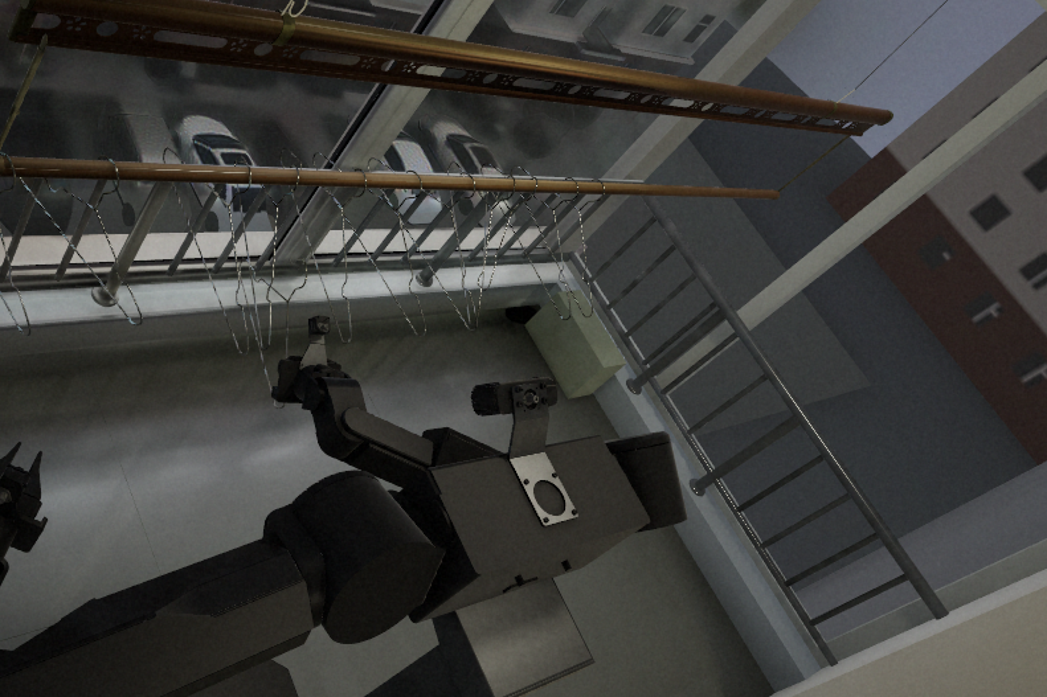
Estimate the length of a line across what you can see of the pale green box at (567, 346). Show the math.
Actual size ~ 23.6 cm
Opposite edges: (545, 361), (602, 325)
Size in pixels = sqrt((602 - 545)**2 + (361 - 325)**2) = 67 px
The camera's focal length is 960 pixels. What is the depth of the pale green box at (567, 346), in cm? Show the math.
Depth = focal length * actual size / size in pixels = 960 * 23.6 / 67 = 338.1 cm
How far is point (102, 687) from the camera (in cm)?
69.8
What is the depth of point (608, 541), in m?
1.01
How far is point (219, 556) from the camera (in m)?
0.82
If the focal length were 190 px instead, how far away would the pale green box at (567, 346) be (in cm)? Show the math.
Depth = focal length * actual size / size in pixels = 190 * 23.6 / 67 = 66.9 cm
